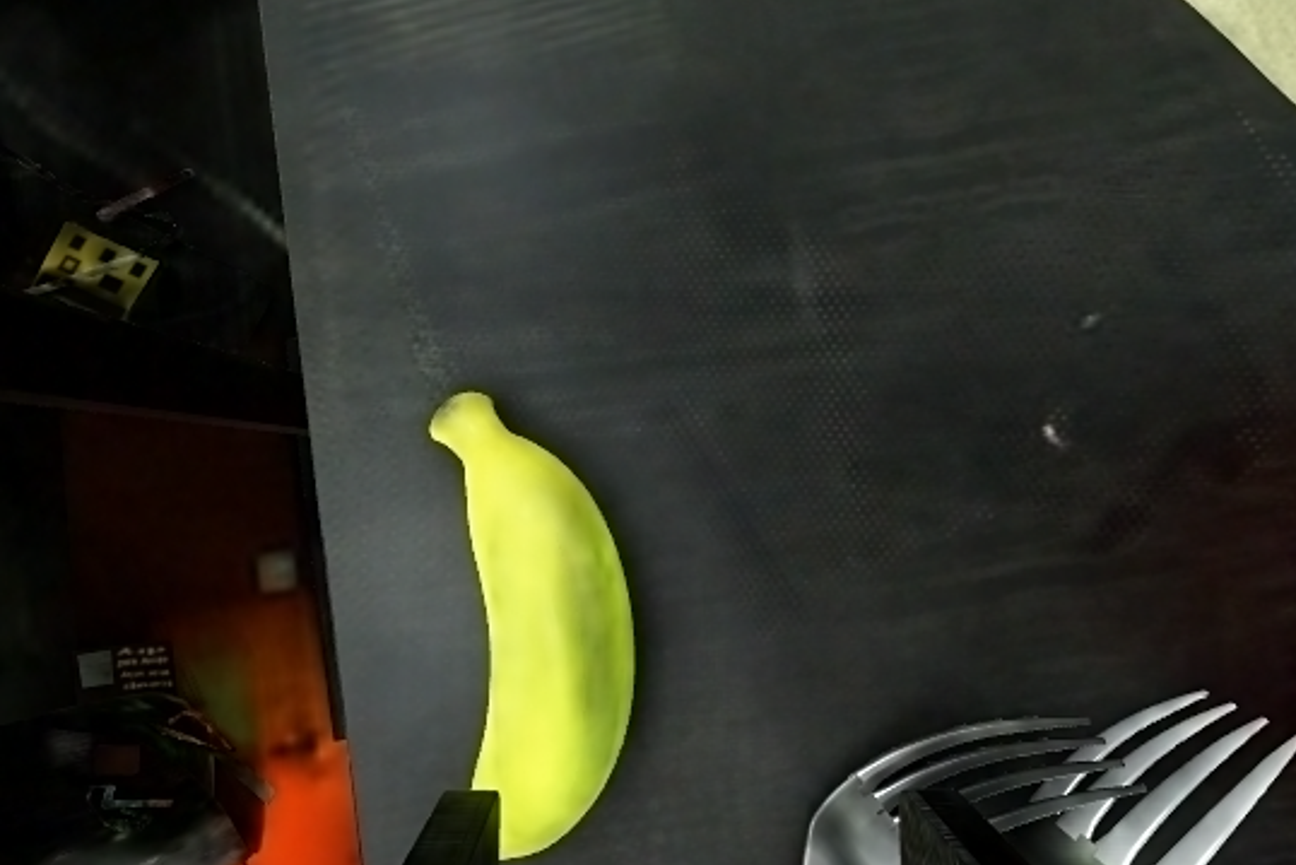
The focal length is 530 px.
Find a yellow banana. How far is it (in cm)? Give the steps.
Pixel: (535, 560)
Edge pixels: (521, 436), (567, 831)
Size in pixels = sqrt((567 - 521)^2 + (831 - 436)^2) = 398 px
Physical size ≈ 7.4 cm
Depth = focal length * physical size / size in pixels = 530 * 7.4 / 398 = 9.9 cm
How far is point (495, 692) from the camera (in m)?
0.10
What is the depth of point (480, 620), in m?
0.13
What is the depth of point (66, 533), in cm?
87.1
